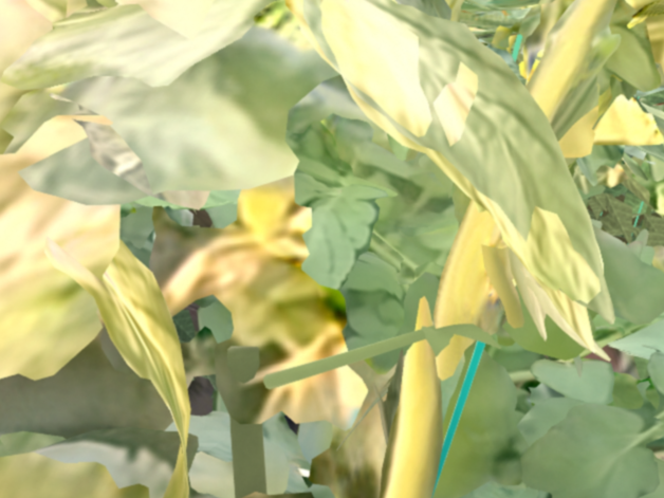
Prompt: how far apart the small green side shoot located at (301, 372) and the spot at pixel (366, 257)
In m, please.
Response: 0.504 meters

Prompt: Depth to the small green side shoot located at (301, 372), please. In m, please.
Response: 0.368 meters

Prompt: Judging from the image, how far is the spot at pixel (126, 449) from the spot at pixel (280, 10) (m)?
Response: 0.209 meters

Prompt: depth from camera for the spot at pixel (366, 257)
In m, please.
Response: 0.870 meters

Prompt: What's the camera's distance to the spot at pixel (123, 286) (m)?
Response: 0.245 meters

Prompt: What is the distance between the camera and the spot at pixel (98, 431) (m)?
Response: 0.407 meters

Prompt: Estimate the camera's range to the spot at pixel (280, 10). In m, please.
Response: 0.225 meters

